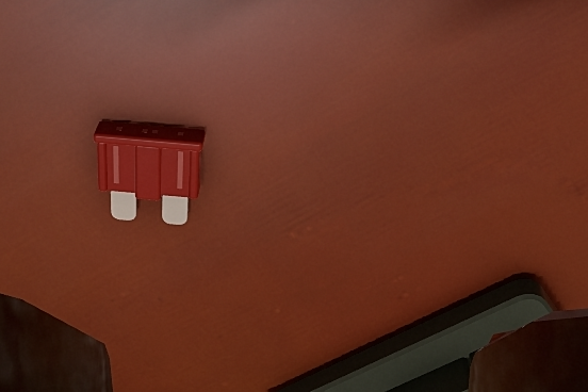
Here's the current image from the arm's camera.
Does the TCP fall short of the red fuse located at (129, 165) after 0.05 meters along its heading? Return a boolean. true
Relative to the hand, does the red fuse located at (129, 165) fall on the left or right? left
Robot self-check: advance 0.036 meters in gripper direction; still short of pixel (312, 263)? Return a boolean. true
From the fingertips, how far forward (along the gripper axis) is pixel (522, 243)? Give it in m. Number only. 0.080
Tell me which way, left or right, the TCP should go for pixel (522, 243). right
